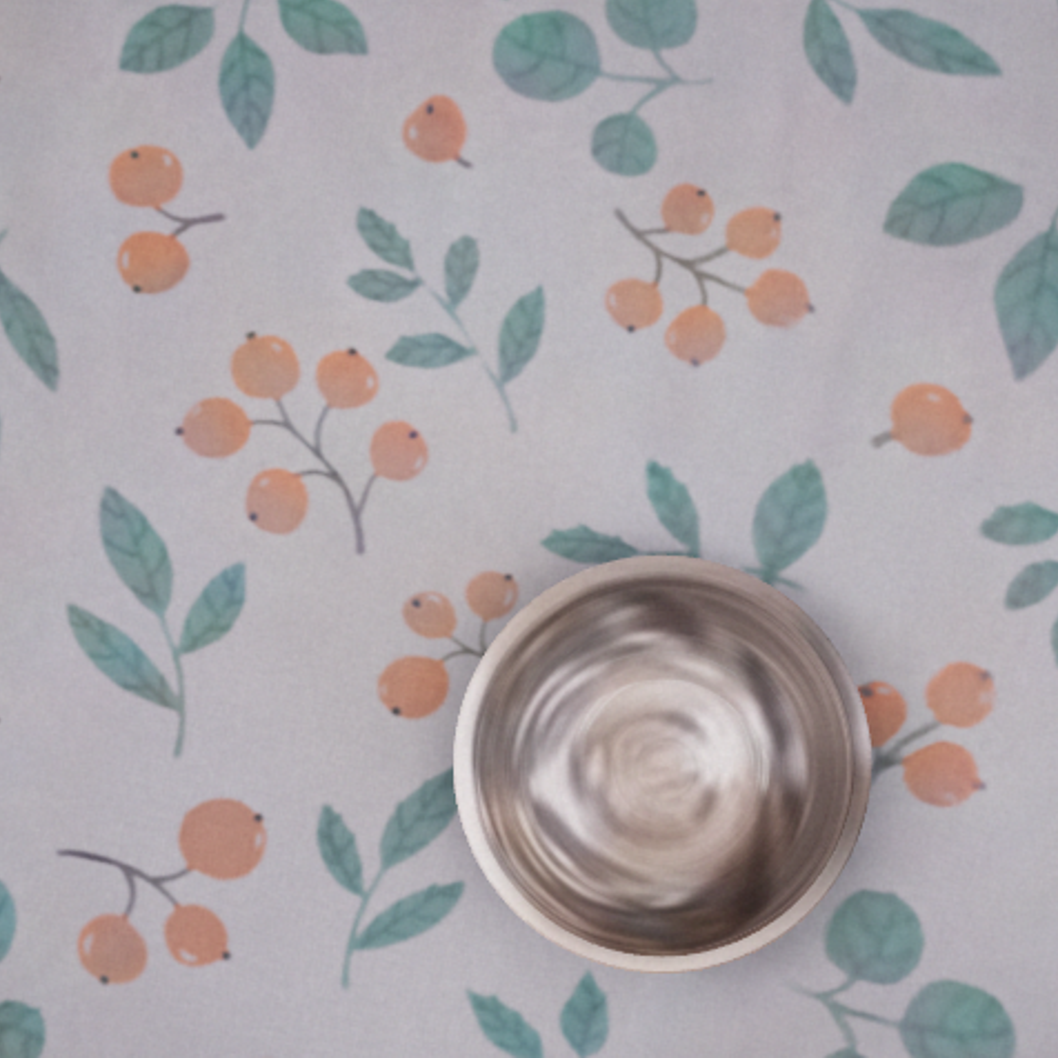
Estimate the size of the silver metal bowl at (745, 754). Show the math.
True size: about 13.0 cm
Edge pixels: (662, 555), (662, 972)
Size in the image = 972 - 555 = 417 px
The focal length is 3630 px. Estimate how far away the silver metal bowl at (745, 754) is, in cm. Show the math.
Depth = focal length * true size / size in the image = 3630 * 13.0 / 417 = 113.2 cm
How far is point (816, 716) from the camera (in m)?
1.162
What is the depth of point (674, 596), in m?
1.163
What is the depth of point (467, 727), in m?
1.141
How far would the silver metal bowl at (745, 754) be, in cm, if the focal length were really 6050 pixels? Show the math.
Depth = focal length * true size / size in the image = 6050 * 13.0 / 417 = 188.6 cm
